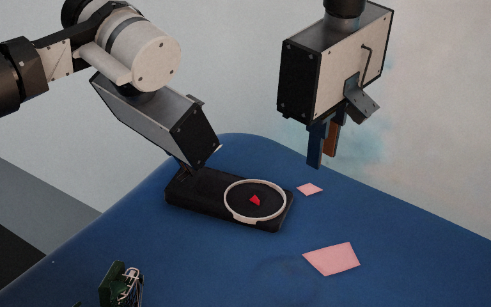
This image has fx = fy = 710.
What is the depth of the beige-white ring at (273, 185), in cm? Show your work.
True size ≈ 8.3 cm
Edge pixels: (223, 201), (286, 201)
Size in pixels = 286 - 223 = 63 px
Distance = focal length · true size / size in pixels = 710 · 8.3 / 63 = 93.5 cm
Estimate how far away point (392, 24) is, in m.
1.239
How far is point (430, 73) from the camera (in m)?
1.245
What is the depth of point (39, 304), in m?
0.822
